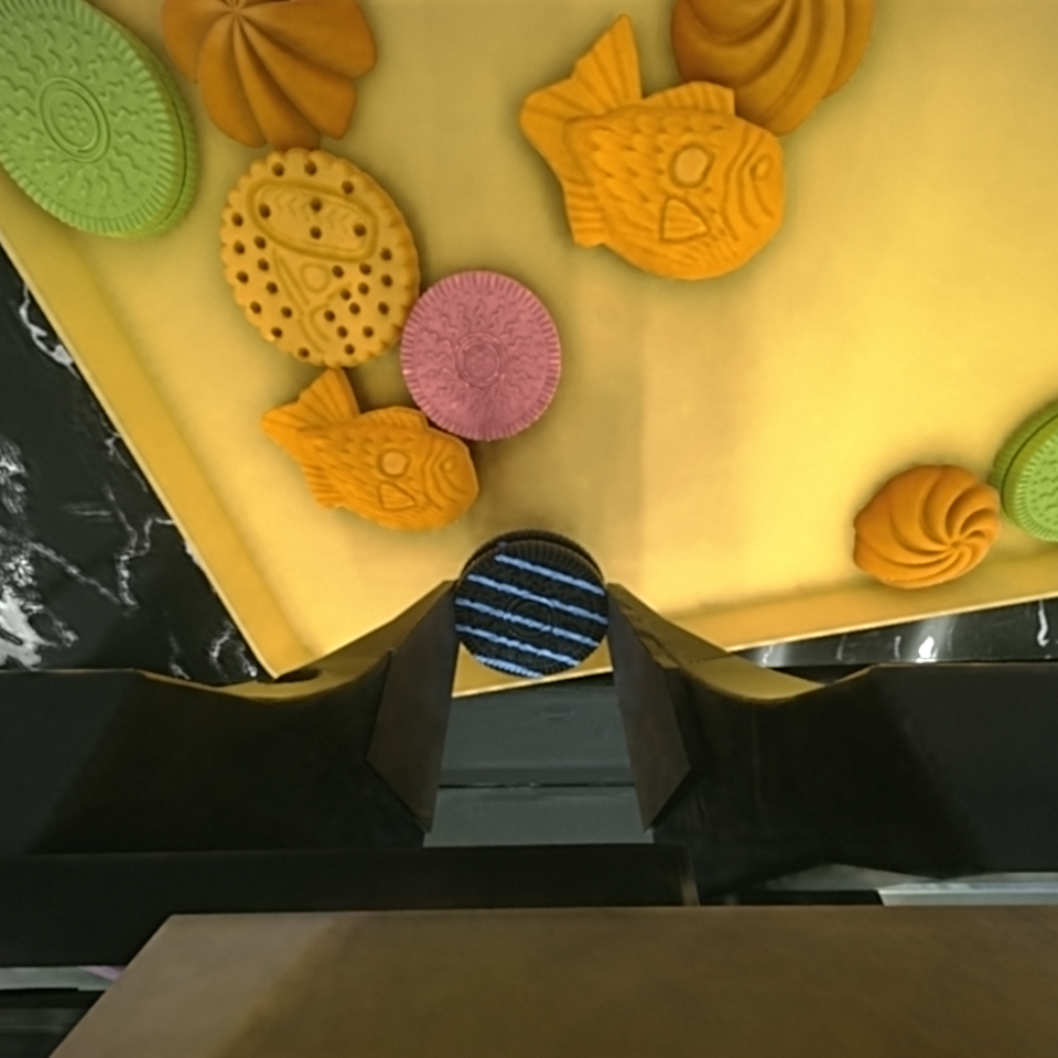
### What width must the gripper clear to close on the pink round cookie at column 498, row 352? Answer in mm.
Approximately 44 mm.

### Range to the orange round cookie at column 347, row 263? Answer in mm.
Estimated at 121 mm.

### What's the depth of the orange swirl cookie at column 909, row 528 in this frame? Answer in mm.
144 mm.

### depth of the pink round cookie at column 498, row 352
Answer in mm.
Somewhere near 132 mm.

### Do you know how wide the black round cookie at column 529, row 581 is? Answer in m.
The black round cookie at column 529, row 581: about 0.044 m.

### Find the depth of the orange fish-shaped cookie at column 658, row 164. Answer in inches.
The orange fish-shaped cookie at column 658, row 164 sits about 4.2 in away.

